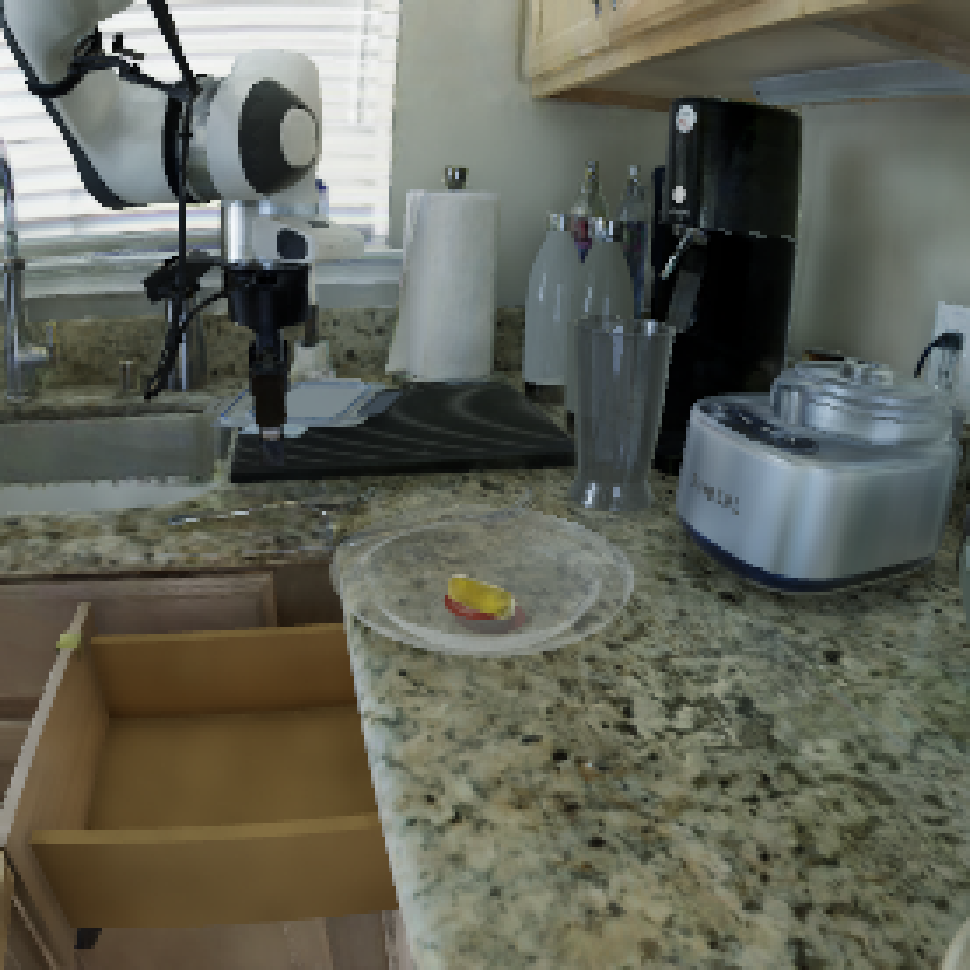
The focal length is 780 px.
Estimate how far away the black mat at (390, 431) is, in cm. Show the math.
Real size ≈ 39.2 cm
Opposite edges: (235, 439), (556, 424)
Size in the image = √((556 - 235)² + (439 - 424)²) = 321 px
Depth = focal length × real size / size in the image = 780 × 39.2 / 321 = 95.3 cm
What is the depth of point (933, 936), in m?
0.292
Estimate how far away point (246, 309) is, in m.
0.612
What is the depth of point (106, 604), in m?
0.663
